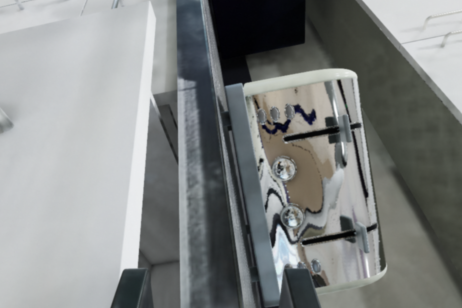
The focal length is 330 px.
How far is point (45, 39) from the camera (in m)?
0.29
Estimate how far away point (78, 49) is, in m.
0.27
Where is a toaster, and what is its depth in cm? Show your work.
Location: (302, 193)
Edge pixels: (285, 75), (323, 294)
Size in pixels = √((323 − 285)² + (294 − 75)²) = 222 px
Physical size ≈ 25.8 cm
Depth = focal length × physical size ÷ size in pixels = 330 × 25.8 ÷ 222 = 38.4 cm
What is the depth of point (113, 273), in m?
0.14
